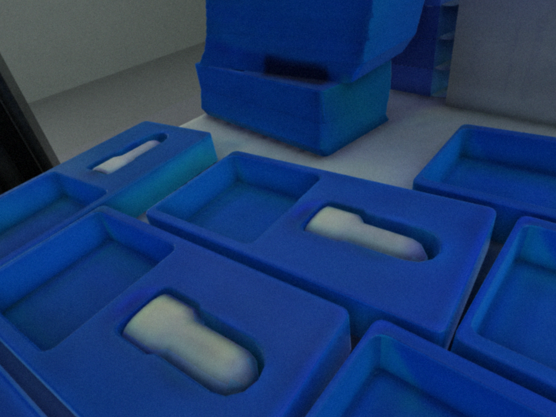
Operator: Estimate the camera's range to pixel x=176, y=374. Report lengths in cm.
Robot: About 12.6 centimeters
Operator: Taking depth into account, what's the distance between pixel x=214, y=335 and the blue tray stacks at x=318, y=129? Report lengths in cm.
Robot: About 17.4 centimeters
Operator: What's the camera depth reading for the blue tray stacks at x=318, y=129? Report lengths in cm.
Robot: About 27.0 centimeters
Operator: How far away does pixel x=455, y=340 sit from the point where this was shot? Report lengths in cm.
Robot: About 12.5 centimeters
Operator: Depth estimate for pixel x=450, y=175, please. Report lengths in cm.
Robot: About 23.8 centimeters
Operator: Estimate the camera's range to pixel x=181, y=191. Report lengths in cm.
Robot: About 22.7 centimeters
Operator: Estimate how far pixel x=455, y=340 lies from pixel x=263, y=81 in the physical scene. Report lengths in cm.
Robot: About 22.9 centimeters
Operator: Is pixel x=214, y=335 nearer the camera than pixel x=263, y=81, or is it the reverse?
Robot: Pixel x=214, y=335
